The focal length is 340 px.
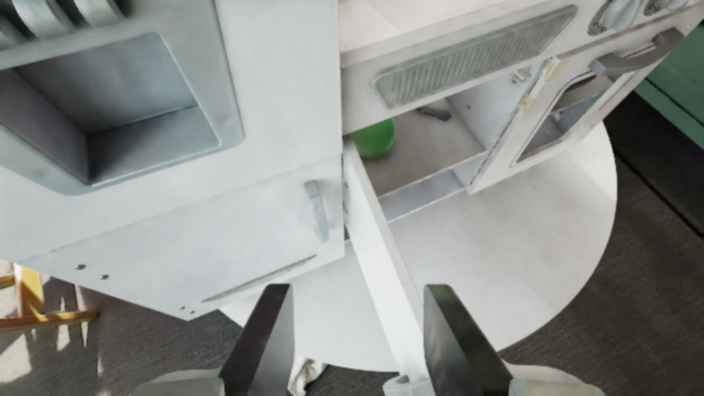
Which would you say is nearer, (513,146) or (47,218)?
(47,218)

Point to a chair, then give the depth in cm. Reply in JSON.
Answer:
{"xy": [25, 283], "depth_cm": 113.9}

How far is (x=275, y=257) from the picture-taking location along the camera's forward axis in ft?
1.42

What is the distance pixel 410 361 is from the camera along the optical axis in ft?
0.95

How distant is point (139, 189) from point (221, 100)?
0.09 metres

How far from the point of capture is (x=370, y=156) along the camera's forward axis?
0.48 metres

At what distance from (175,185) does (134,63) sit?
81mm

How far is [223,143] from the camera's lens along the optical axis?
0.719 feet

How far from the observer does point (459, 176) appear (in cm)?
60.0

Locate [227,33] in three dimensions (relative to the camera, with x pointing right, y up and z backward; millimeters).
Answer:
(-59, 78, -160)

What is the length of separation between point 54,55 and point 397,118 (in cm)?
43.8

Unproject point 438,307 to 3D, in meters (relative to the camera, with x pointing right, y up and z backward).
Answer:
(0.018, -0.023, -0.071)

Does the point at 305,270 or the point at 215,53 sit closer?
the point at 215,53

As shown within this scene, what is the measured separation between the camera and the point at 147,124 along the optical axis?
22.6 cm

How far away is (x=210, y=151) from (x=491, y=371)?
211 millimetres

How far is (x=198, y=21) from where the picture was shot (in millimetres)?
150

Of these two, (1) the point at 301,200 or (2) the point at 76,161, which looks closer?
(2) the point at 76,161

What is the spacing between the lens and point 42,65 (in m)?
0.18
